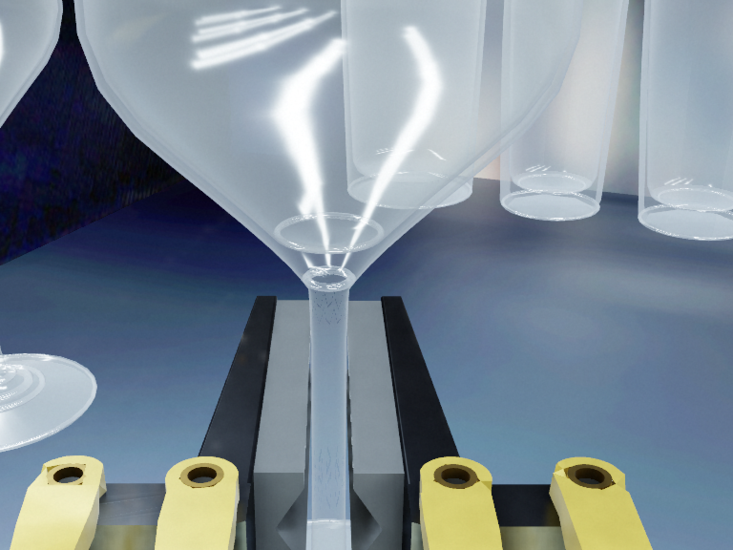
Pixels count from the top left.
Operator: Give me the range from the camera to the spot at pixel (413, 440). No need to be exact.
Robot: About 14 centimetres.
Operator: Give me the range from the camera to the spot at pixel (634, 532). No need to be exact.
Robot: About 12 centimetres.
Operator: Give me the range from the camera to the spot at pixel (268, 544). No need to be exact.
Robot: About 14 centimetres.
